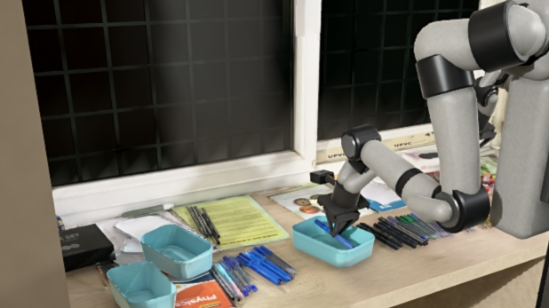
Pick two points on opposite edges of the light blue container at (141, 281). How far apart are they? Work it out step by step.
Physical size ≈ 11.2 cm
Opposite edges: (117, 302), (173, 284)
Size in the image = √((173 − 117)² + (302 − 284)²) = 59 px
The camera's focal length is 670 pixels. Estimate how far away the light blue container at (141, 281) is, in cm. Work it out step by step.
Distance from the camera = focal length × physical size / size in the image = 670 × 11.2 / 59 = 127.2 cm
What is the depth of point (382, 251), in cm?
153.1
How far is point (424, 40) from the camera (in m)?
1.051
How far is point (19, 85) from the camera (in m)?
0.823
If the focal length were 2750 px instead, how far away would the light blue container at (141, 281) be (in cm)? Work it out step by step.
Distance from the camera = focal length × physical size / size in the image = 2750 × 11.2 / 59 = 522.0 cm
